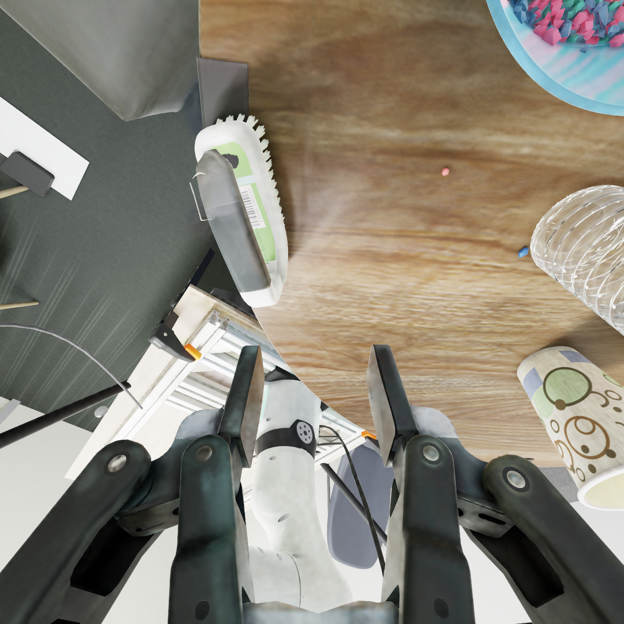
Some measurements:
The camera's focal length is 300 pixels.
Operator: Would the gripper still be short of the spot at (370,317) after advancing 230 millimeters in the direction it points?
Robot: no
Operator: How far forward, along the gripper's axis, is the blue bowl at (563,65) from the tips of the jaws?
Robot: Looks like 79 millimeters.
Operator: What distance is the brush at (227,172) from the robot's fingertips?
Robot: The brush is 92 millimeters away.
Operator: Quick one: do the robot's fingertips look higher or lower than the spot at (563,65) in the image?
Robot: The robot's fingertips are lower in the image.
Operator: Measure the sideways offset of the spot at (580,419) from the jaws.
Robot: 207 millimeters to the right or so.
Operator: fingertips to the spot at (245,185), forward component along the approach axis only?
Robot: Still 94 millimeters.
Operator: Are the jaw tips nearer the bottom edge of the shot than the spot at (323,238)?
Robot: Yes.
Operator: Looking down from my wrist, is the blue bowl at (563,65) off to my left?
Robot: no
